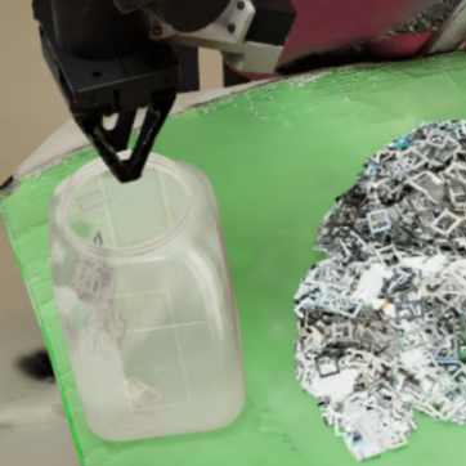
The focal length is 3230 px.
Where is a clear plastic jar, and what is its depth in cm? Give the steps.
Position in the image: (131, 331)
Edges: (58, 311), (231, 279)
Span in the image = sqrt((231 - 58)^2 + (311 - 279)^2) = 176 px
Physical span: about 11.1 cm
Depth = focal length * physical span / span in the image = 3230 * 11.1 / 176 = 203.7 cm
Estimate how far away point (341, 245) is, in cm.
218.9
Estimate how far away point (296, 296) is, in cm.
215.9
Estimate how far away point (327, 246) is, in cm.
218.8
